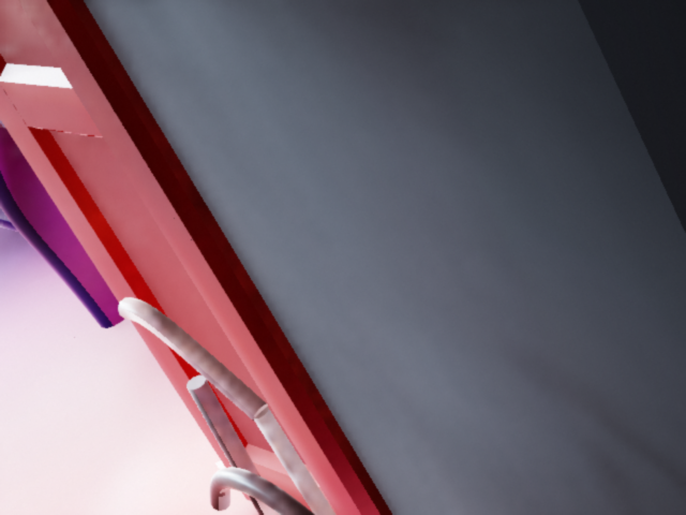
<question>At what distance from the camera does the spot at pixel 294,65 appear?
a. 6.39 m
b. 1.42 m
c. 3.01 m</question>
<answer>b</answer>
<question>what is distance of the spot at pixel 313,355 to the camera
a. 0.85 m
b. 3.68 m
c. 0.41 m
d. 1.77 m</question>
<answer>d</answer>
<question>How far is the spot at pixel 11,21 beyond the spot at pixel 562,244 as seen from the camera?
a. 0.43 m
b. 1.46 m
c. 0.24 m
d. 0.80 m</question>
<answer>a</answer>
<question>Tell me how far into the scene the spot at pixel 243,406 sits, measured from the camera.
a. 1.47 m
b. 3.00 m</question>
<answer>a</answer>
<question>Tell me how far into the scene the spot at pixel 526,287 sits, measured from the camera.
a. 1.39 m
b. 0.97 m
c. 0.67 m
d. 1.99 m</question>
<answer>a</answer>
